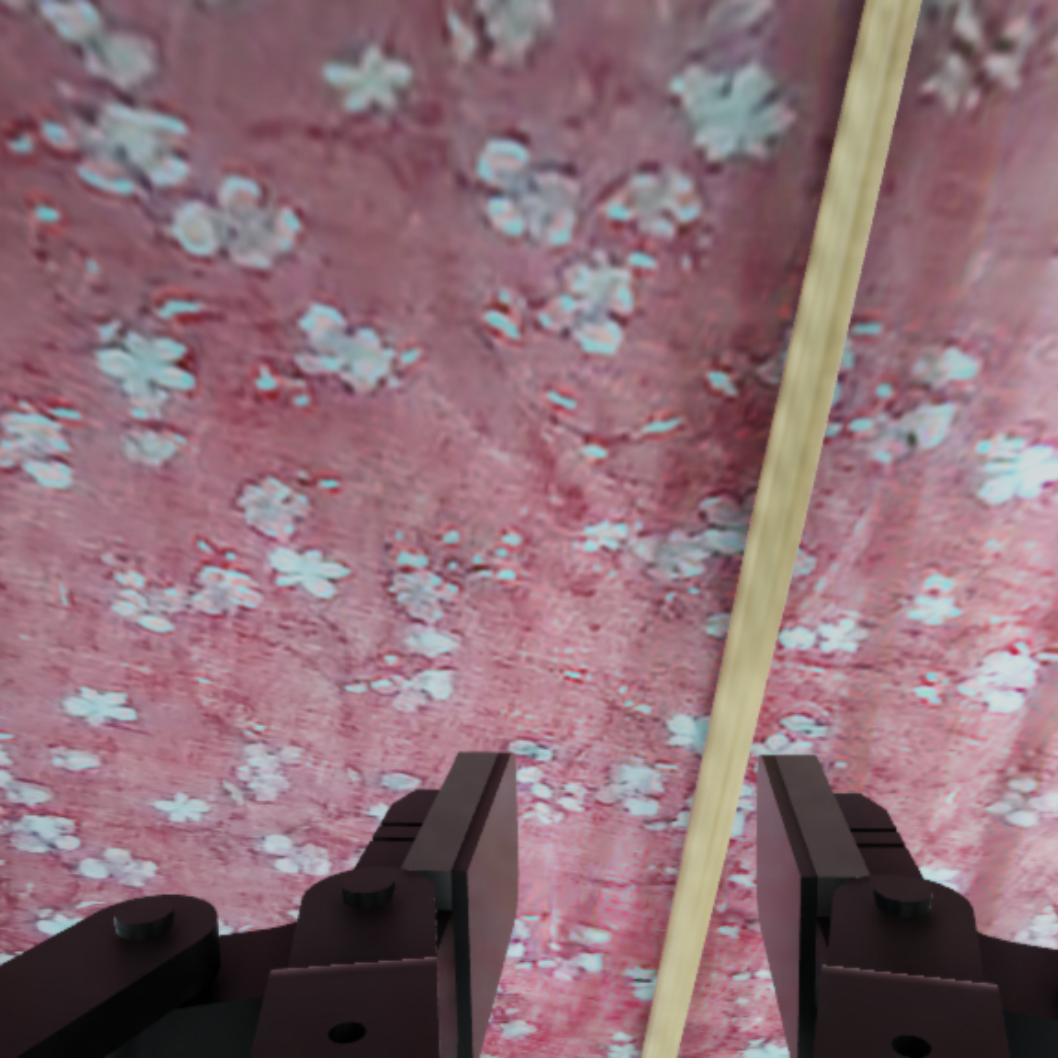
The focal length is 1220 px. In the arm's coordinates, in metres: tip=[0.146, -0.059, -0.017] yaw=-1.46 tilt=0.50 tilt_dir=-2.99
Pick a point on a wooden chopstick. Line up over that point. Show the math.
Wooden chopstick: at (820, 331)
Spot straight below the gripper: (632, 608)
Offset right in the picture ≈ 0.023 m
Offset up in the picture ≈ 0.051 m
Picture right, in the arm's axes = (cos(yaw), sin(yaw)) = (cos(-1.46), sin(-1.46)) = (0.111, -0.994)
Picture up, in the arm's axes = (-sin(yaw), cos(yaw)) = (0.994, 0.111)
Move = offset right * picture right + offset up * picture up = 0.023 * (0.111, -0.994) + 0.051 * (0.994, 0.111) = (0.053, -0.017) m
New position = tip + move = (0.146, -0.059) + (0.053, -0.017) = (0.199, -0.076) m
Length of the move = sqrt(0.053^2 + (-0.017)^2) = 0.056 m
Lined up before the move (within 0.02 m)? 0.056 >= 0.02, so no
